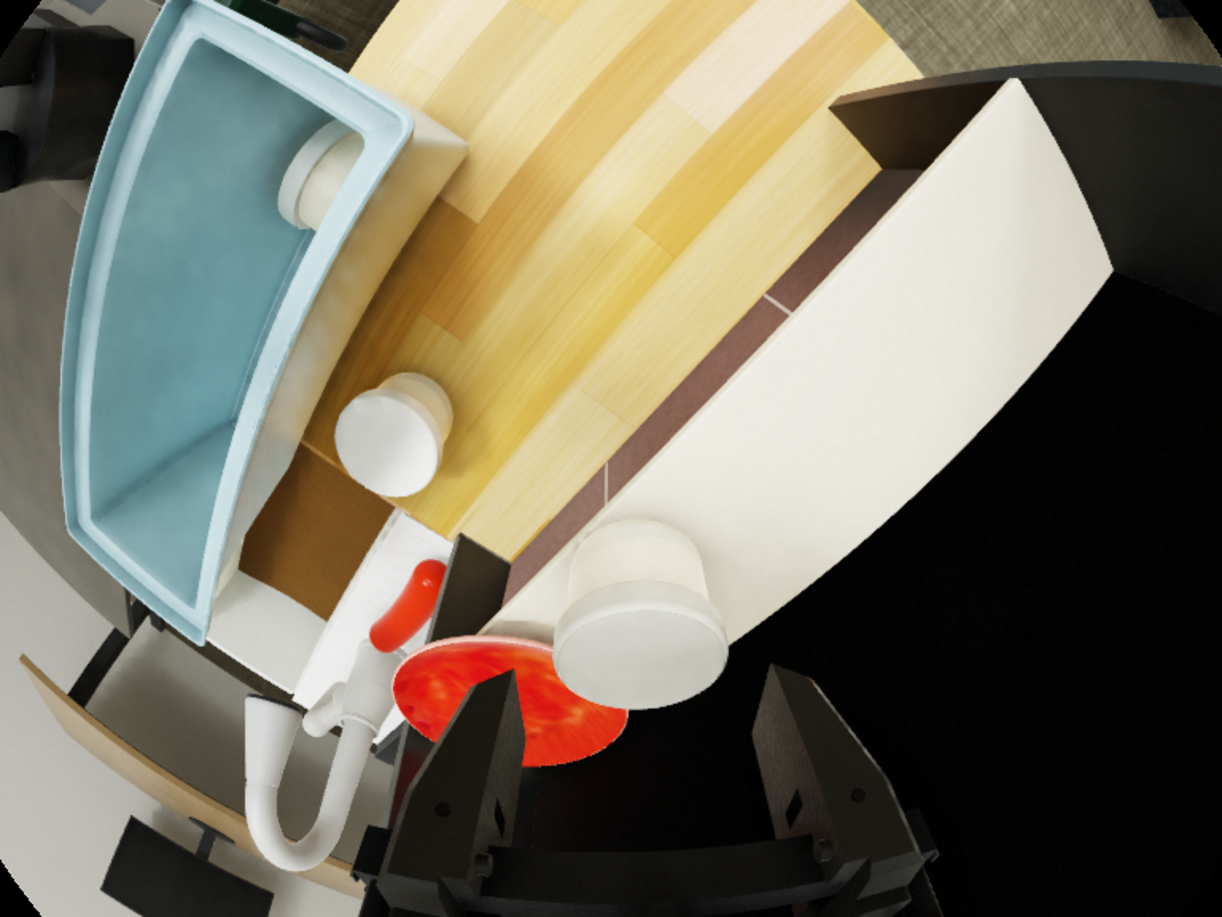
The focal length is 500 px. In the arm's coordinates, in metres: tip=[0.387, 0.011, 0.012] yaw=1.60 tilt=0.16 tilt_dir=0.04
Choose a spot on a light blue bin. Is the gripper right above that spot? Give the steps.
Light blue bin: at (250, 349)
Going straight down, the gripper lands at: (639, 652)
Error right in the image ≈ -0.223 m
Error up in the image ≈ 0.036 m
Image right, in the arm's axes = (cos(yaw), sin(yaw)) = (cos(1.60), sin(1.60)) = (-0.029, 1.000)
Image up, in the arm's axes = (-sin(yaw), cos(yaw)) = (-1.000, -0.029)
Move = error right * image right + error up * image up = -0.223 * (-0.029, 1.000) + 0.036 * (-1.000, -0.029) = (-0.030, -0.224) m
Goal = tip + move = (0.387, 0.011) + (-0.030, -0.224) = (0.357, -0.213) m
Distance to move = sqrt((-0.030)^2 + (-0.224)^2) = 0.226 m
Lined up (within 0.02 m)? 0.226 >= 0.02, so no
